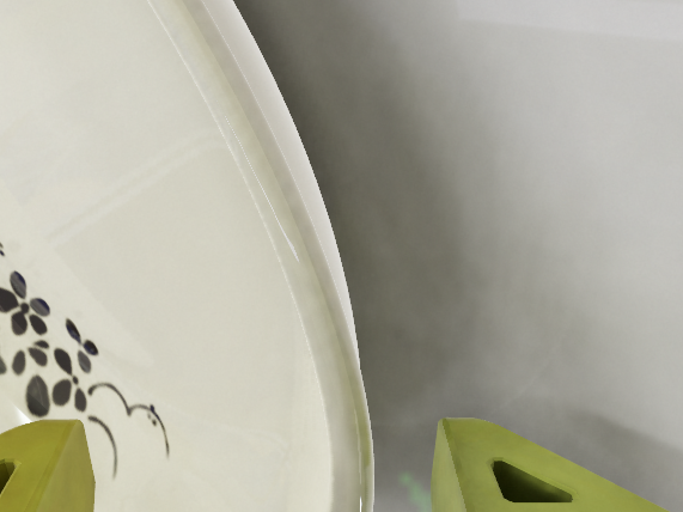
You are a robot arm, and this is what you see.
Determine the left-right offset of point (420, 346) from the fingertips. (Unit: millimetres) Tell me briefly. The left/right gap between the gripper fingers and point (420, 346) measures 18 millimetres to the right.
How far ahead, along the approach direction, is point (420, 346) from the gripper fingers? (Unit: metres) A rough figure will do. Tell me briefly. In the gripper's forward direction, the gap from the tips to point (420, 346) measures 0.02 metres.
